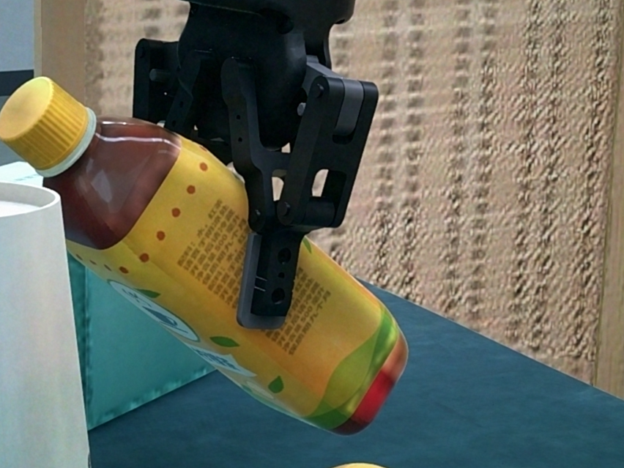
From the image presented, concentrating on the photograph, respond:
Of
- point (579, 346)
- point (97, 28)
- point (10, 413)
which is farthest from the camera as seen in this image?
point (579, 346)

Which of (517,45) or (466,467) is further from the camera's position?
(517,45)

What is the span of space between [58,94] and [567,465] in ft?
1.178

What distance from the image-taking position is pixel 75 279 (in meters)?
1.019

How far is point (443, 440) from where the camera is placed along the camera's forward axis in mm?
1029

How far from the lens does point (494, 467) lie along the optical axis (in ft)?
3.251

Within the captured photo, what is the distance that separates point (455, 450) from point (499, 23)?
0.548m

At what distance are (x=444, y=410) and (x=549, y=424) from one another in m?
0.057

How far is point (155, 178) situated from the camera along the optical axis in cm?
77.5

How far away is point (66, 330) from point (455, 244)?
3.582ft

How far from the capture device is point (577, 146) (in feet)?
5.068

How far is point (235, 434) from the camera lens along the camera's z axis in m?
1.033

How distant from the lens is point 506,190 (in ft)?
5.003

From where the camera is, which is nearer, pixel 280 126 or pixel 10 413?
pixel 10 413

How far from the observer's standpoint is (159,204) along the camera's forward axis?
777 mm

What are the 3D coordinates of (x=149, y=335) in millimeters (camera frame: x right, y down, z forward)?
(-85, 53, 1074)

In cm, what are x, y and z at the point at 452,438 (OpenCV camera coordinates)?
(7.1, 10.3, 103.3)
